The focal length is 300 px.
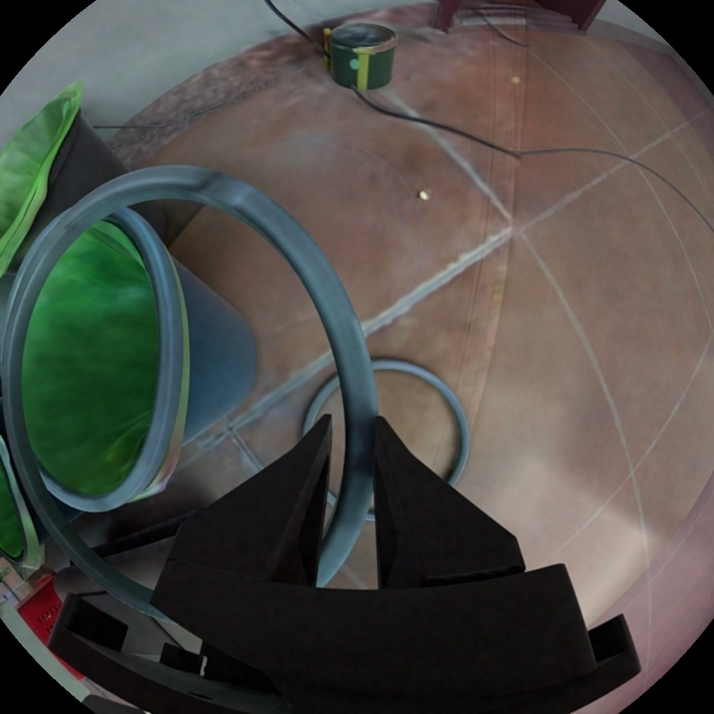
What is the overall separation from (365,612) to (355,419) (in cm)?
8.0

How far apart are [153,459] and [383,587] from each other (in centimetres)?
16.5

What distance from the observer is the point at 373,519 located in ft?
1.444

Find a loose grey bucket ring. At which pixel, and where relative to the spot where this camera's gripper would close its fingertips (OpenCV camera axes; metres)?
(450, 480), offset (0.151, 0.169, 0.326)

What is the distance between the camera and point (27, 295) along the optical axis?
0.113 metres

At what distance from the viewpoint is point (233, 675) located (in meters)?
0.043

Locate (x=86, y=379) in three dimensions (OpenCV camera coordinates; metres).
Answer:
(-0.345, 0.029, 0.281)

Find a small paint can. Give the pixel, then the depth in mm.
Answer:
[348, 69], 413 mm

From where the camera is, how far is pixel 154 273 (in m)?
0.162

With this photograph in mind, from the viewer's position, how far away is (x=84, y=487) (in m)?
0.169

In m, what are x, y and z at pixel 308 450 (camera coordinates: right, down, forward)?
(-0.013, 0.025, 0.079)

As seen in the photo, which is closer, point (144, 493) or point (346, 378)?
point (346, 378)

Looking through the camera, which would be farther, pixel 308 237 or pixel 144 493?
pixel 144 493

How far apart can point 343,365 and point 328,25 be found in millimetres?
760

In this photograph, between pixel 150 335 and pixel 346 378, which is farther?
pixel 150 335

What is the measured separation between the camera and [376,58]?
38.2 cm

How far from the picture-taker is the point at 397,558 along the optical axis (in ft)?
0.182

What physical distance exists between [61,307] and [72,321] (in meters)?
0.033

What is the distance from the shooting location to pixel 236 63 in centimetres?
37.0
